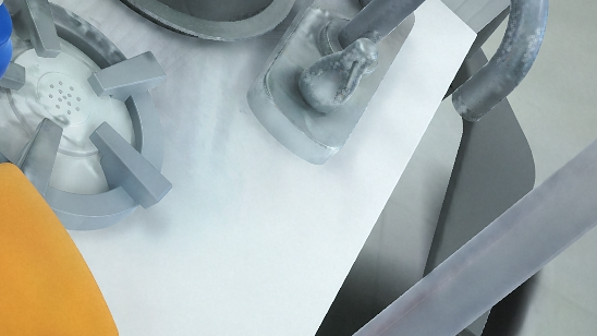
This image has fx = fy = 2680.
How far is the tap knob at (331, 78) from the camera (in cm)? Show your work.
True size ≈ 5.1 cm
Edges: (306, 104), (370, 40)
Size in the image = sqrt((370 - 306)^2 + (104 - 40)^2) = 91 px
Depth = focal length * true size / size in the image = 2680 * 5.1 / 91 = 150.2 cm
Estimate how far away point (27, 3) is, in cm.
132.7
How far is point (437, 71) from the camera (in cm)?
154.7
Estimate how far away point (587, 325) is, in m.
2.957
